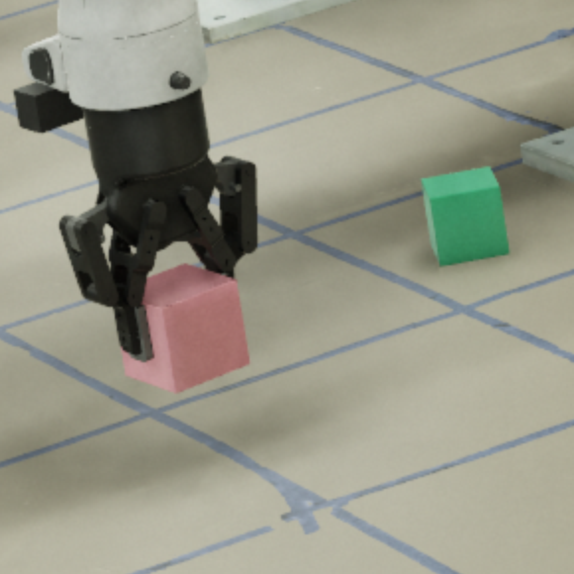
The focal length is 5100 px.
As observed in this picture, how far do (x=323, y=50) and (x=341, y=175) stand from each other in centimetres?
32.8

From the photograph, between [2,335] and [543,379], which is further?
[2,335]

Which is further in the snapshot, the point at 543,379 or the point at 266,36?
the point at 266,36

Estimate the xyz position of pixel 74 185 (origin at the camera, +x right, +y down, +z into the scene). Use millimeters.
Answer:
(-160, -76, 3823)

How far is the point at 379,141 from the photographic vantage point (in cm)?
380.6

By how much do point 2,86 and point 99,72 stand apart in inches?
38.59

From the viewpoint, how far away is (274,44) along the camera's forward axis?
13.425 feet

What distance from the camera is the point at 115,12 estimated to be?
3.12m

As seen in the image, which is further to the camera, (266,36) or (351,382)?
(266,36)

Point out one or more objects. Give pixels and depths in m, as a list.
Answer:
- green cube (481, 232): 3.509 m
- pink cube (194, 317): 3.195 m

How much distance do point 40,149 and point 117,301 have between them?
750 mm

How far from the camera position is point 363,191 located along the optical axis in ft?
12.14

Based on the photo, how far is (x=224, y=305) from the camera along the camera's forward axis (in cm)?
320.7

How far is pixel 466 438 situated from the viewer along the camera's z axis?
3199 millimetres

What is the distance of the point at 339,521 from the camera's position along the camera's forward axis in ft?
10.17

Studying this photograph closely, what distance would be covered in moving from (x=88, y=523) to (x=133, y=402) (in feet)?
0.68

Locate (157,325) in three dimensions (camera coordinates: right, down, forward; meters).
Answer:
(-0.081, 0.024, 3.190)

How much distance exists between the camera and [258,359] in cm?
339.6
